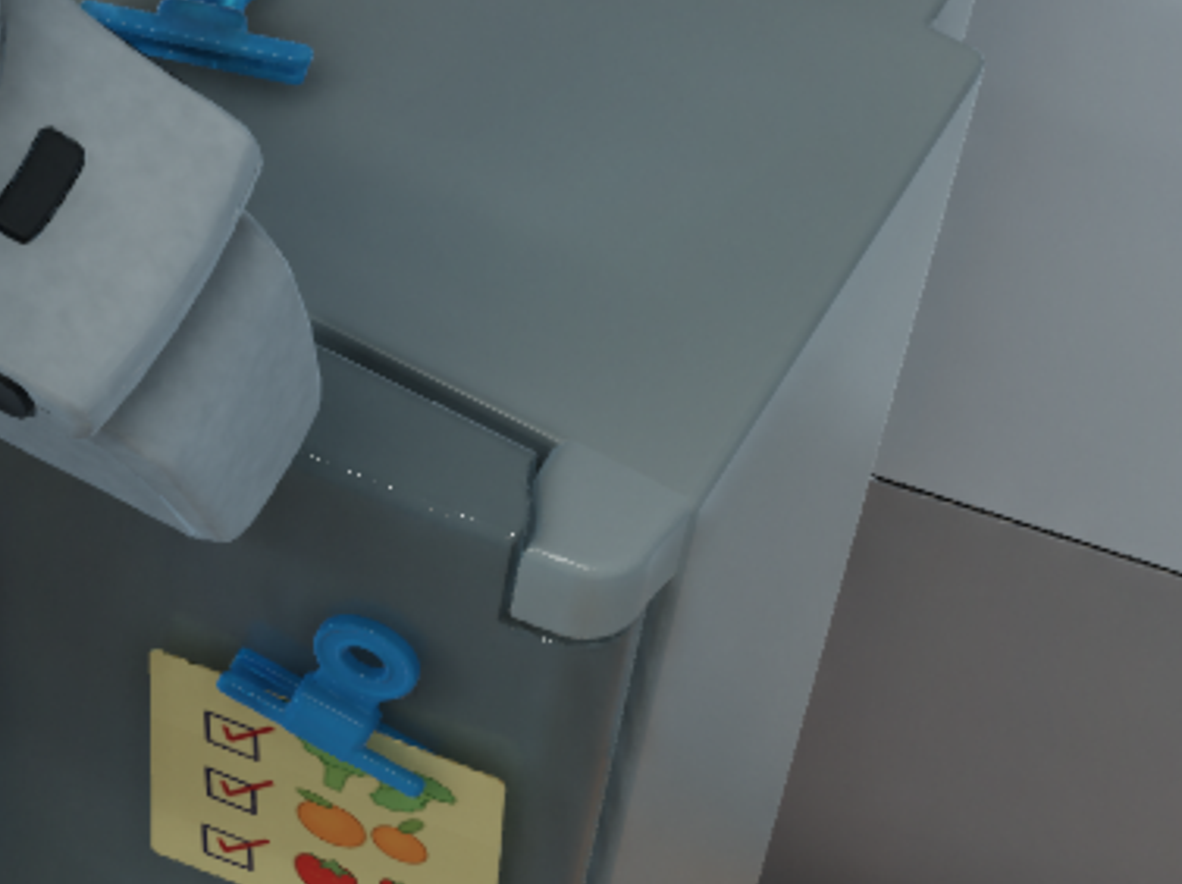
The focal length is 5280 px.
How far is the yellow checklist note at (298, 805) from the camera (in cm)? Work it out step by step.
Physical span ≈ 8.4 cm
Edge pixels: (150, 749), (498, 881)
Span in pixels = √((498 - 150)² + (881 - 749)²) = 372 px
Distance = focal length · physical span / span in pixels = 5280 · 8.4 / 372 = 119.2 cm
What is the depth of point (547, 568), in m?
1.095
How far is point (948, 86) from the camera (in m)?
1.194
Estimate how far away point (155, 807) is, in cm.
119.9
